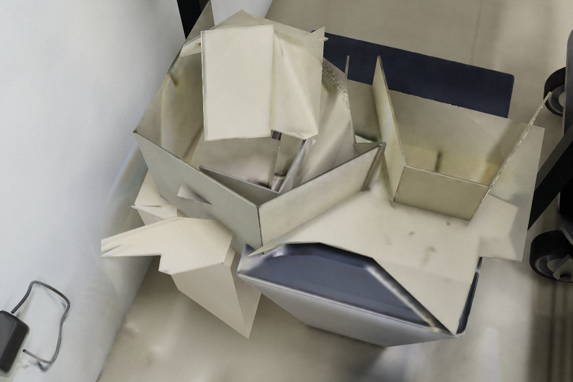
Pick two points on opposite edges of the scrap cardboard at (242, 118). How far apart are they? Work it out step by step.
Actual span ≈ 25.4 cm
Edge pixels: (150, 172), (321, 74)
Span in pixels = √((321 − 150)² + (172 − 74)²) = 197 px
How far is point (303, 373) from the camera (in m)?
0.998
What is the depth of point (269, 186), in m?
0.676
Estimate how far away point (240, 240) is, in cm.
69.6
